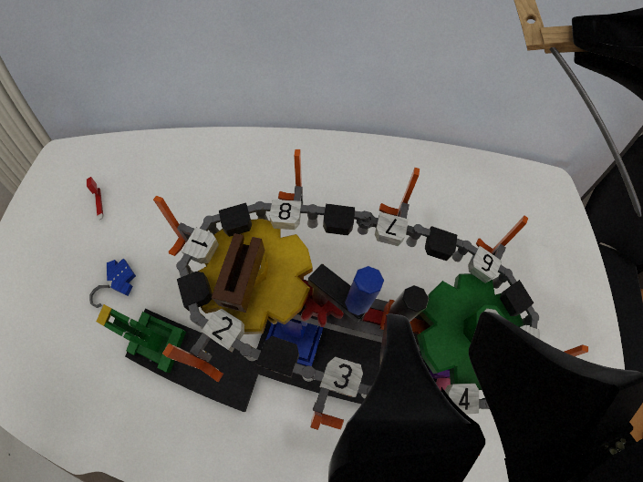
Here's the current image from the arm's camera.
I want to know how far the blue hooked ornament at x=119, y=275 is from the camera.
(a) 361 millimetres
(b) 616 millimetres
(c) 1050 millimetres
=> (a)
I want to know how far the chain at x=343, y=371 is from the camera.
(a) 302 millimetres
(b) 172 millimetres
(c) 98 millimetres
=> (b)
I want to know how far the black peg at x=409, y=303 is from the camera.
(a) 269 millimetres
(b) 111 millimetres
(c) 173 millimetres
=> (c)
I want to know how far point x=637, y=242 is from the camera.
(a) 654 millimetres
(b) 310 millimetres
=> (a)
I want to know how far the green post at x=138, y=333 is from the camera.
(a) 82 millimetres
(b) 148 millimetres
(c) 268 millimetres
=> (c)
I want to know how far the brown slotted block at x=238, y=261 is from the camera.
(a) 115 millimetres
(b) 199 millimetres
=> (b)
